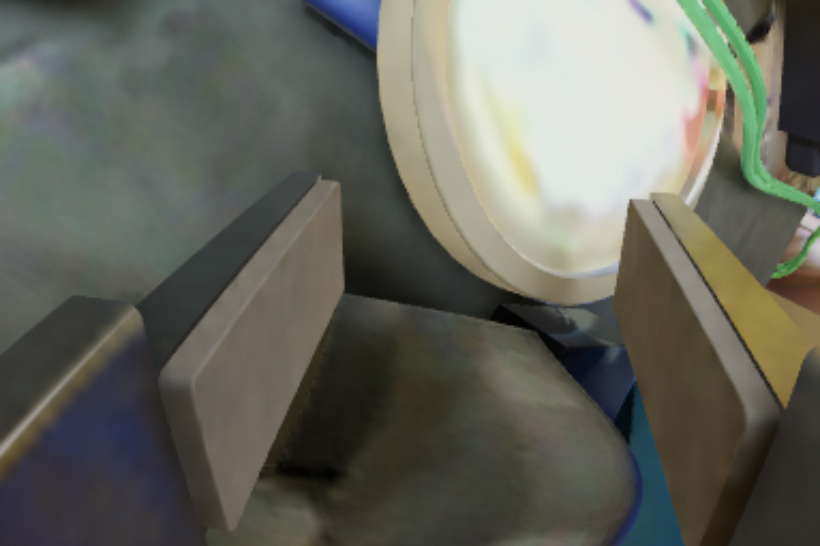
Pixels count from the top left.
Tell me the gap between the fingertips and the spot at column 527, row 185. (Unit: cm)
3.6

